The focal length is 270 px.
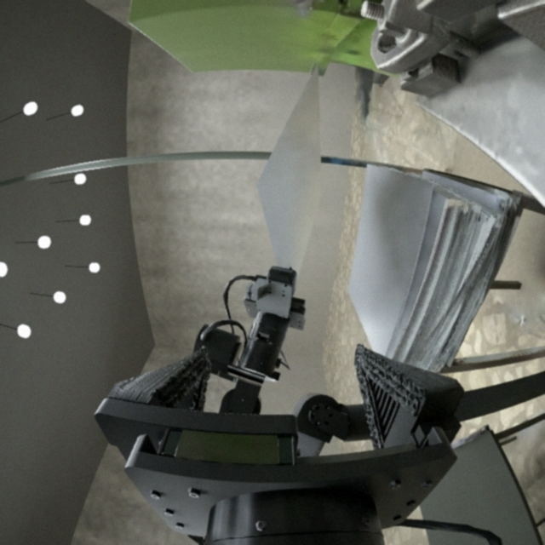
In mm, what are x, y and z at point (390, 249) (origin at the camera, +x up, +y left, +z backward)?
(46, -239, -520)

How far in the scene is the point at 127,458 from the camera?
0.280 feet

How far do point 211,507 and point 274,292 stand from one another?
0.334 meters

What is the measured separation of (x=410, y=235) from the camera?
1.422 ft

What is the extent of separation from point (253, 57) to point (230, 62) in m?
0.166

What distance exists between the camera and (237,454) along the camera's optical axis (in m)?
0.065

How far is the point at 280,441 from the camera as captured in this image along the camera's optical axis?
0.070 meters

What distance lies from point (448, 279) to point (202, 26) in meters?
1.168

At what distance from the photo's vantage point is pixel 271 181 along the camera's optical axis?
29.6cm

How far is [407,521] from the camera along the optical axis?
0.322ft

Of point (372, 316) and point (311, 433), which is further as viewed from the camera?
point (372, 316)

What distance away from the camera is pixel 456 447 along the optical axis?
18.89 inches

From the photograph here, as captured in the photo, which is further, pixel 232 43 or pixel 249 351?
pixel 232 43

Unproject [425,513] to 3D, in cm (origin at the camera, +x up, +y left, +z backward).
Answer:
(-71.5, -45.4, -49.9)

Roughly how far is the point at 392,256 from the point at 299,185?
0.236m

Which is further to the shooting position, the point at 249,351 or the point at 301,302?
the point at 301,302

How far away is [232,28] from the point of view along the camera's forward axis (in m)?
0.771

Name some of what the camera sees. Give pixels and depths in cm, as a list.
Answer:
- grey metal sheet [284,184]: 35.1 cm
